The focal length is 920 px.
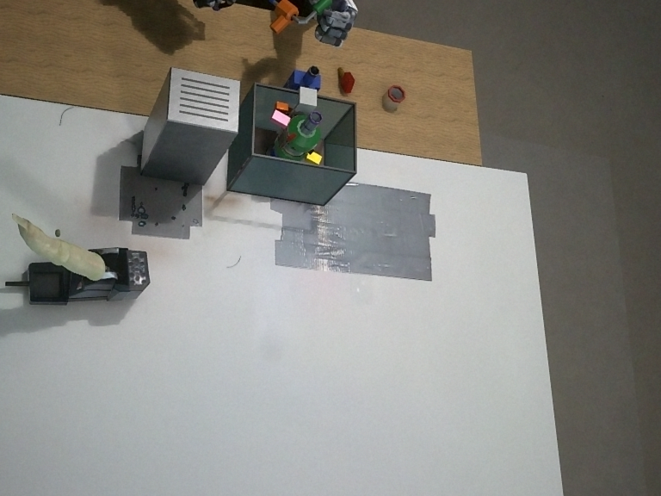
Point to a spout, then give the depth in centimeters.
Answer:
(286, 13), 157.4 centimeters

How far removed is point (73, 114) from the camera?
162.8 centimetres

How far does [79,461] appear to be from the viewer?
1.440 meters

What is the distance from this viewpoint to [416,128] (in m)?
1.899

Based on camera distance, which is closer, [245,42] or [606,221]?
[245,42]

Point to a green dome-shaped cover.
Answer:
(305, 142)

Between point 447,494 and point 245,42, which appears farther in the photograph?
point 245,42

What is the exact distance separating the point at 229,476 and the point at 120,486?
0.179m

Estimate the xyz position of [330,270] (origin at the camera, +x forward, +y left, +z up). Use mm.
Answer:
(1716, -1, -43)

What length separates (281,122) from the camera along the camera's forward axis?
160.8 cm

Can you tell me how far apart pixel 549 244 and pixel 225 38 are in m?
1.468

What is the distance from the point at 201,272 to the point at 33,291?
291 mm

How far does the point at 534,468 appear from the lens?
68.48 inches

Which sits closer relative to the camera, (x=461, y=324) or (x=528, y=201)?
(x=461, y=324)

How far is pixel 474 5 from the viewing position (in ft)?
10.202

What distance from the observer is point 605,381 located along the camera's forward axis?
2796 mm

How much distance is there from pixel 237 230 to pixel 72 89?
388mm

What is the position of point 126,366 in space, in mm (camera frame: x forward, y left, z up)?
(1517, 337, -196)

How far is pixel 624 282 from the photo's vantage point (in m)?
2.954

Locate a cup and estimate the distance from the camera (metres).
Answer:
(395, 95), 1.896 metres

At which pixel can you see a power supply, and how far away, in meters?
[199,109], 1.469 meters
